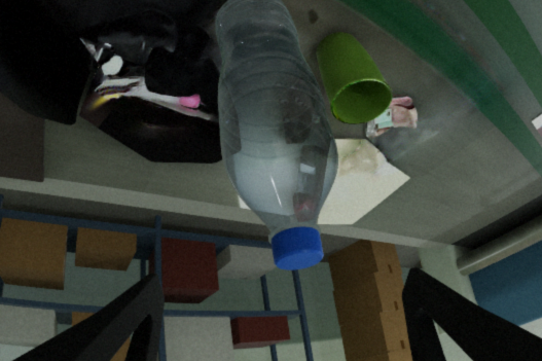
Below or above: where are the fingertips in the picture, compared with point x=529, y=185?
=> Below
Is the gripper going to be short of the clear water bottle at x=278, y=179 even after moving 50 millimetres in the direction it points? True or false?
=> True
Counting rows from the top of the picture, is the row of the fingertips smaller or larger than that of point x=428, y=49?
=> Larger
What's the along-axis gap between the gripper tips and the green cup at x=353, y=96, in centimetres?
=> Approximately 32.6 centimetres
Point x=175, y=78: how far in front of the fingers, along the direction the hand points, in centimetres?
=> Approximately 33.1 centimetres
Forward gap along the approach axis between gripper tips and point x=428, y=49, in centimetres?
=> Approximately 37.6 centimetres
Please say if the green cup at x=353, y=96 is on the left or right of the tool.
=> Right
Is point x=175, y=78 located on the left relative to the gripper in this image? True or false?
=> True
